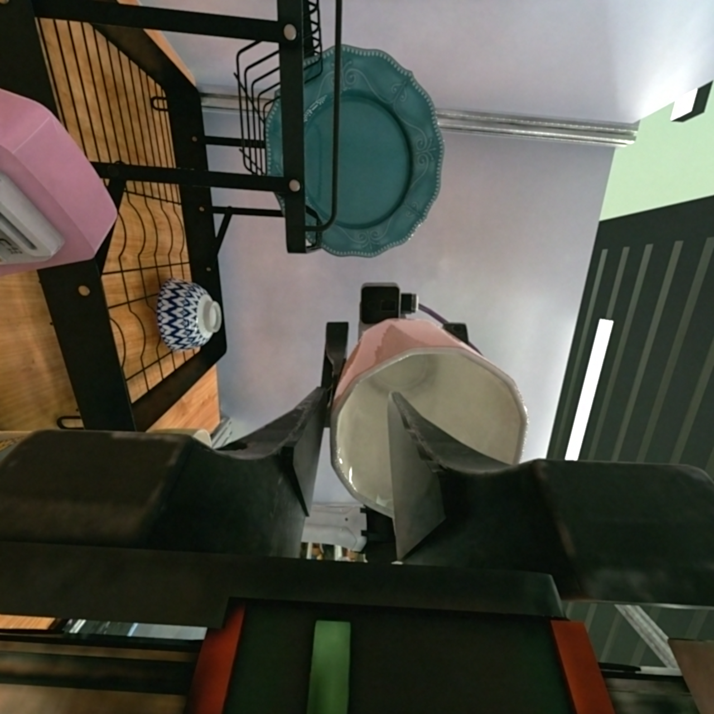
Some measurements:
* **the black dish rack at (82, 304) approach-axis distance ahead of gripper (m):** 0.114
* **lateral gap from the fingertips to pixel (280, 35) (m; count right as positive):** -0.065
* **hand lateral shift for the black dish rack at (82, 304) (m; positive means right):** -0.249
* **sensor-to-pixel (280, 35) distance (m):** 0.211
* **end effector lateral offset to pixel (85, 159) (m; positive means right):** -0.090
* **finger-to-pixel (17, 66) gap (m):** 0.325
